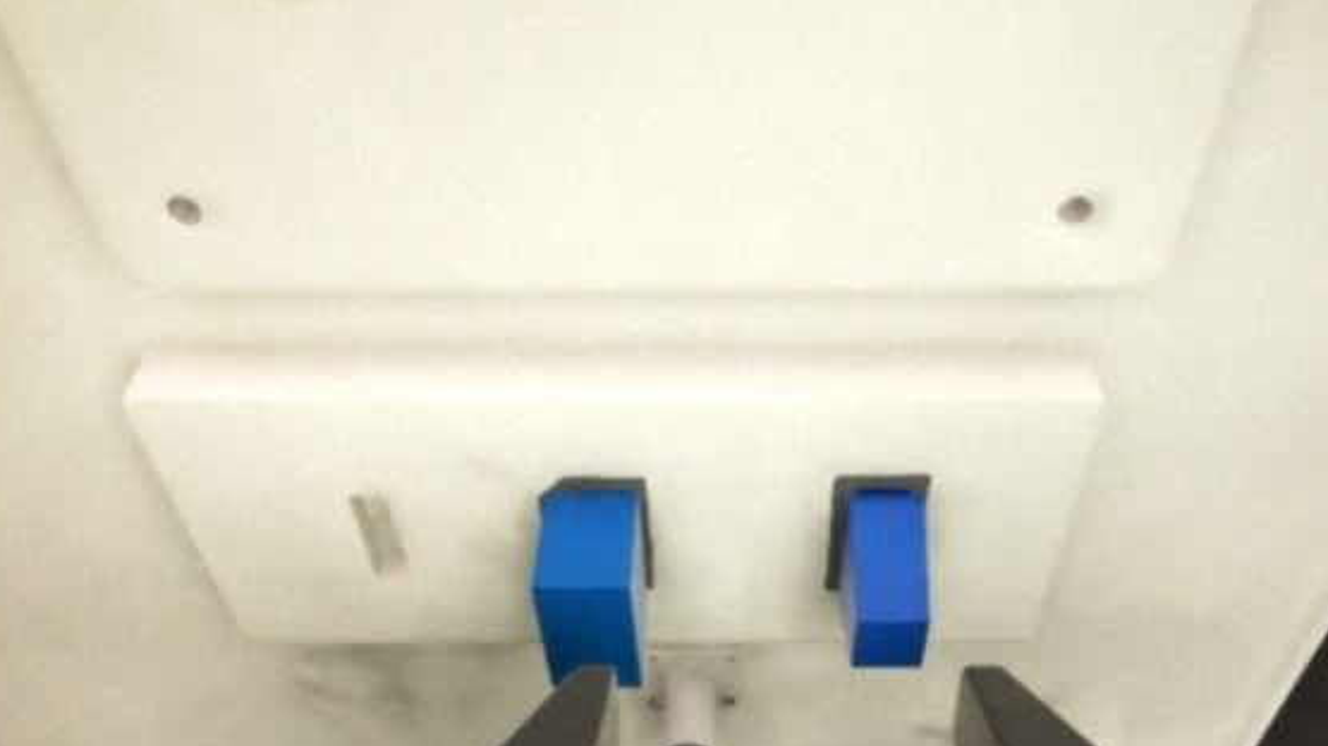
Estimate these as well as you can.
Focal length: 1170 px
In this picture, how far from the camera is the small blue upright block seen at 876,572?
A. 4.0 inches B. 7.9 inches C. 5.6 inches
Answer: C
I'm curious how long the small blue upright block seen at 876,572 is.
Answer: 0.9 inches.
